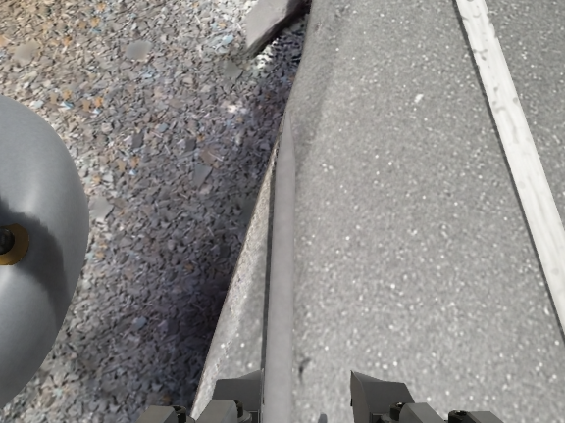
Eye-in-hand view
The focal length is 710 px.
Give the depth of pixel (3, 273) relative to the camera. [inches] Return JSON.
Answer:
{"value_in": 39.6}
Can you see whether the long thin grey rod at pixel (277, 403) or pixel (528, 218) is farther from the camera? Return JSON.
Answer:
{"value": "pixel (528, 218)"}
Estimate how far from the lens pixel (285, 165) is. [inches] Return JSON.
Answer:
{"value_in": 11.3}
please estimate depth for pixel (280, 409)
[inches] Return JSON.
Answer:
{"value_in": 9.6}
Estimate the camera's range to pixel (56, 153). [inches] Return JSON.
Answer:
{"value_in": 44.1}
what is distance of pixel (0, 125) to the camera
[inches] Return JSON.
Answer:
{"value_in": 43.7}
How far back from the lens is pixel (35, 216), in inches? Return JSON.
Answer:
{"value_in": 41.4}
